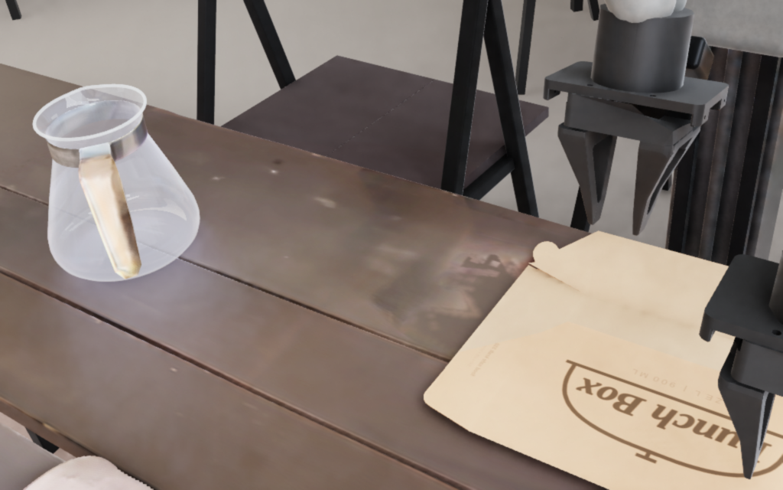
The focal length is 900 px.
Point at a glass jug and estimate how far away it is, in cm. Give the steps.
Position in the image: (102, 173)
Endpoints: (49, 190), (178, 173)
Size in pixels = √((178 − 49)² + (190 − 173)²) = 130 px
Real size ≈ 9.5 cm
Distance = focal length × real size / size in pixels = 900 × 9.5 / 130 = 65.8 cm
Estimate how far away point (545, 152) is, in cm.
206.4
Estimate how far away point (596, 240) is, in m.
0.641
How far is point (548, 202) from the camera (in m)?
1.901
